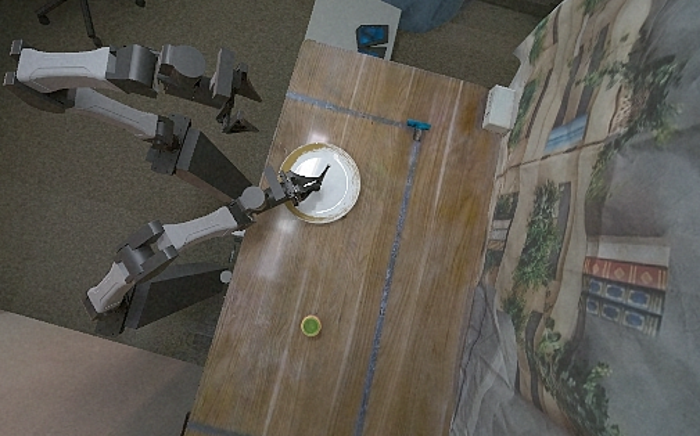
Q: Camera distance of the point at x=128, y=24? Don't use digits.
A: One hundred eighty-six centimetres
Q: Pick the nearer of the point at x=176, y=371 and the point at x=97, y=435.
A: The point at x=97, y=435
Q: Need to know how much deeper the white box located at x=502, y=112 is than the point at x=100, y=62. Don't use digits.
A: Fifty-four centimetres
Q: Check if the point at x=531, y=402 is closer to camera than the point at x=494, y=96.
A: Yes
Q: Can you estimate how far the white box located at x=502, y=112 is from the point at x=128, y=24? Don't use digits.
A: Two hundred twenty-five centimetres
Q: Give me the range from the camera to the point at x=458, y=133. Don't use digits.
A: One hundred nine centimetres
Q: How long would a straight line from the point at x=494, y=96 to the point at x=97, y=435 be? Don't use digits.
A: One hundred seventy-four centimetres
